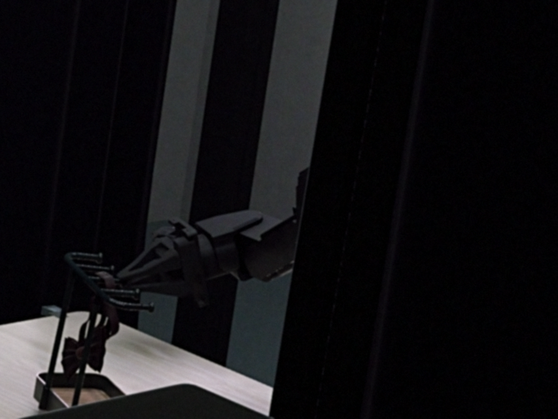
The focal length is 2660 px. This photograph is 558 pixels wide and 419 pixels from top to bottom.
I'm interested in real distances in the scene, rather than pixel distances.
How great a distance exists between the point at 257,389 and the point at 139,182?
4.669ft

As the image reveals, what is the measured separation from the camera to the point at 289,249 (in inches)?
127.26

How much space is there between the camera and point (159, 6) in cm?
491.8

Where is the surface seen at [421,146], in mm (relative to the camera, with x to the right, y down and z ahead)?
(92, -40, 1723)

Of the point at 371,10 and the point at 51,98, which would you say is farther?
the point at 51,98

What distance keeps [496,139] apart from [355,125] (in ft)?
0.450

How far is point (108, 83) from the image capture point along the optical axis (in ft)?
15.984

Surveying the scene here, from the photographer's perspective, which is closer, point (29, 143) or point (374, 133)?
point (374, 133)

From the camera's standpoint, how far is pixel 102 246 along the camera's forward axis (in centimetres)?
502.1

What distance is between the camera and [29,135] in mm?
4768

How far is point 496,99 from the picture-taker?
1734 mm

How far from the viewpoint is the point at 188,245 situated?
3.298 meters

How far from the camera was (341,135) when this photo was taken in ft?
6.078

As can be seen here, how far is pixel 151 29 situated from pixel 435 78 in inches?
127.60

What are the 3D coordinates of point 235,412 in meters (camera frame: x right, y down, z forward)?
(-0.026, 0.120, 1.571)

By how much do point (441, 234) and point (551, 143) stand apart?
0.095 meters

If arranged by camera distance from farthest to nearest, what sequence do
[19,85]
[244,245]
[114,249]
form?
[114,249] > [19,85] > [244,245]
